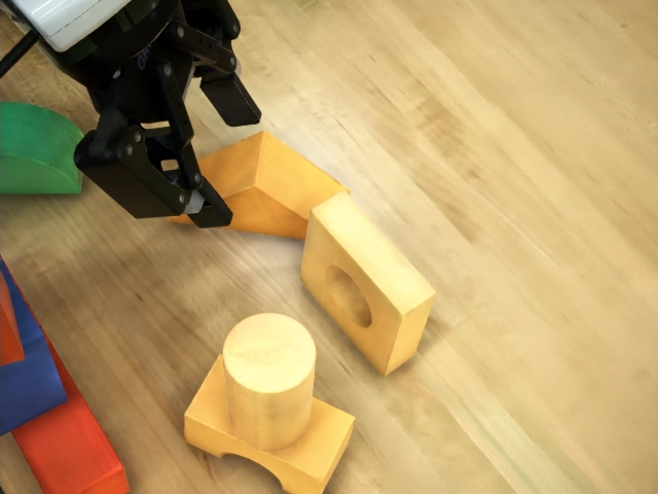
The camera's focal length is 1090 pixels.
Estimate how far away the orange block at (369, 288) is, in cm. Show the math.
Real span: about 9.0 cm
Edge pixels: (308, 217), (418, 344)
Span in the image = sqrt((418 - 308)^2 + (344 - 217)^2) = 168 px
Depth = focal length * real span / span in the image = 1090 * 9.0 / 168 = 58.4 cm
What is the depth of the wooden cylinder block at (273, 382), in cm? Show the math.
Real span: about 3.9 cm
Edge pixels: (225, 382), (313, 382)
Span in the image = 313 - 225 = 88 px
Depth = focal length * real span / span in the image = 1090 * 3.9 / 88 = 48.3 cm
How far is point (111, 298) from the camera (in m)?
0.60
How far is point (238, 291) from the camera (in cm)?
61.2
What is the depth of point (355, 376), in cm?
59.1
